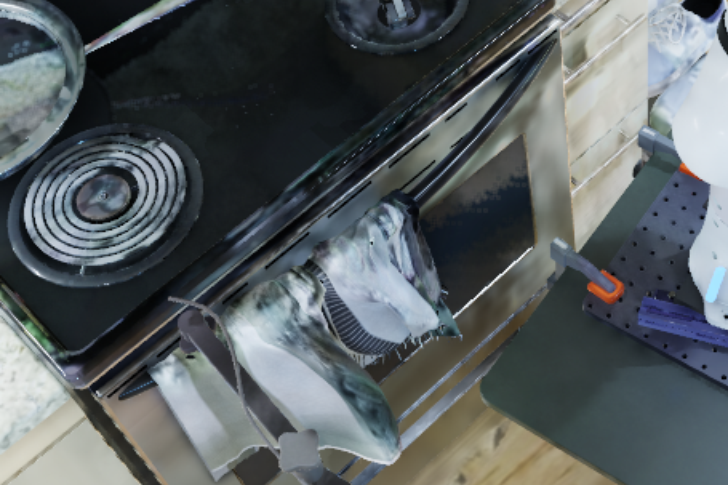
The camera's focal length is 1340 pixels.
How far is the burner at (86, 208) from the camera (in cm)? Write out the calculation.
True span ≈ 18.9 cm
Endpoints: (30, 237), (180, 162)
Apparent span = √((180 - 30)² + (237 - 162)²) = 168 px
Depth = focal length · true span / apparent span = 1340 · 18.9 / 168 = 150.7 cm
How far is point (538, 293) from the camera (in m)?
2.198
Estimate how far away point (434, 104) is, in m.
1.646
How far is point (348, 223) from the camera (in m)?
1.647
